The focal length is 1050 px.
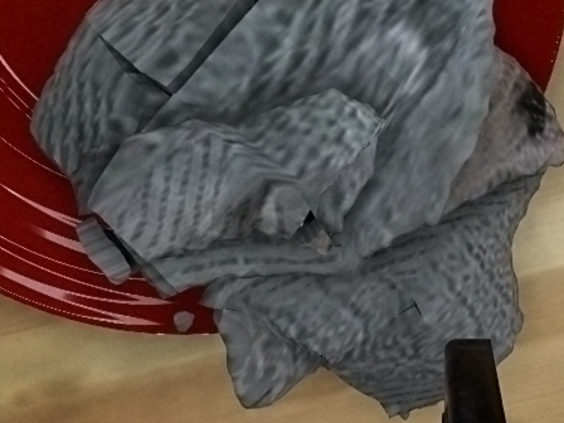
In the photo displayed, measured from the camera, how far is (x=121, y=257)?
32.8 centimetres

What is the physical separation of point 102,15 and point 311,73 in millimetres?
70

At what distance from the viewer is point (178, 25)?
11.92 inches

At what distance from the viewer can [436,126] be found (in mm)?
284

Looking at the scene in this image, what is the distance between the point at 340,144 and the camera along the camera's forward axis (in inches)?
11.09

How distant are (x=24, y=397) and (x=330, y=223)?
17.7 cm

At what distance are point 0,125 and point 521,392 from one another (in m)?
0.213

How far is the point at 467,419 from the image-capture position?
13.2 cm

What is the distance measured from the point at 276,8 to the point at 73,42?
0.232 feet

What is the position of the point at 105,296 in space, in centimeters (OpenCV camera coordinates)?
(-6.0, 2.9, 37.7)

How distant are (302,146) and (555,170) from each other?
12.6 cm

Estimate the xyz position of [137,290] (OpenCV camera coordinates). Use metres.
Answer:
(-0.049, 0.027, 0.377)

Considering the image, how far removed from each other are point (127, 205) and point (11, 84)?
0.325 feet

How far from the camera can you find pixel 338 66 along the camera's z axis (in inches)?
11.35

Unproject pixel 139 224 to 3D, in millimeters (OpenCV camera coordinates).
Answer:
(-40, 3, 306)

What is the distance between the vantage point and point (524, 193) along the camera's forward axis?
33.1 cm

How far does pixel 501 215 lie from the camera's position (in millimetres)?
325

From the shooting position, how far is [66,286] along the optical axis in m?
0.378
